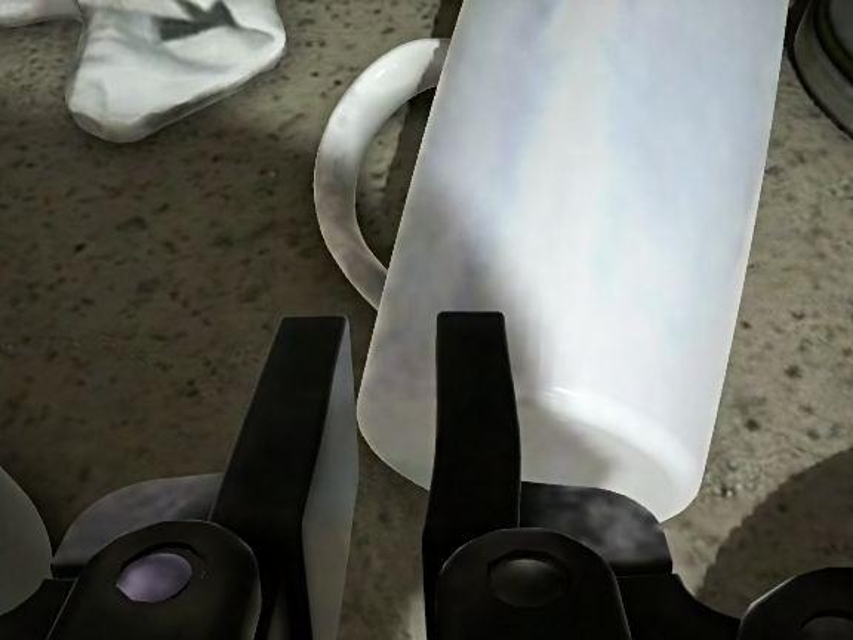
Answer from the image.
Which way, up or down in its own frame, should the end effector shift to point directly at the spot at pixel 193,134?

Down.

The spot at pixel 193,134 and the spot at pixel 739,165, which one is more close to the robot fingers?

The spot at pixel 739,165.

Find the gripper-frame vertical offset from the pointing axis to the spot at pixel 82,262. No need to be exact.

Down: 5 cm.

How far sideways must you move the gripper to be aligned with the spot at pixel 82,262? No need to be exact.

Left: 10 cm.

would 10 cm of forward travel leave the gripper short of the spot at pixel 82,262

Yep.

